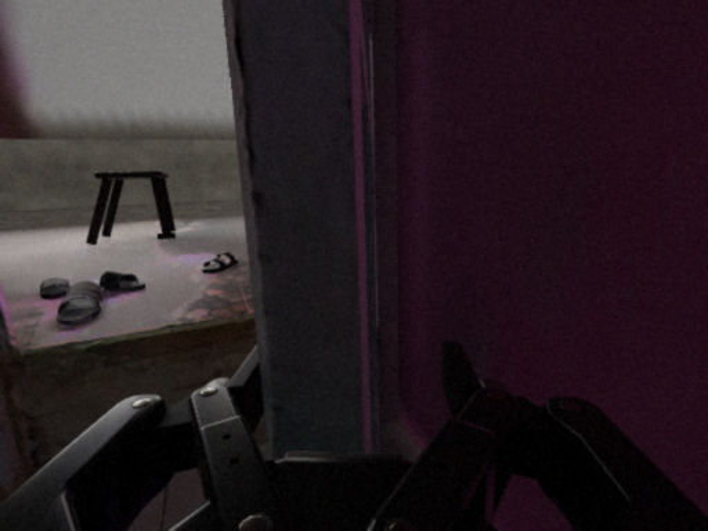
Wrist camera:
extra depth of the dark sandal at 50,291 over point 490,502 = 115.7cm.
depth of point 185,520 = 7.4cm.
the slide sandal at 82,292 z distance from camera = 105.6cm.
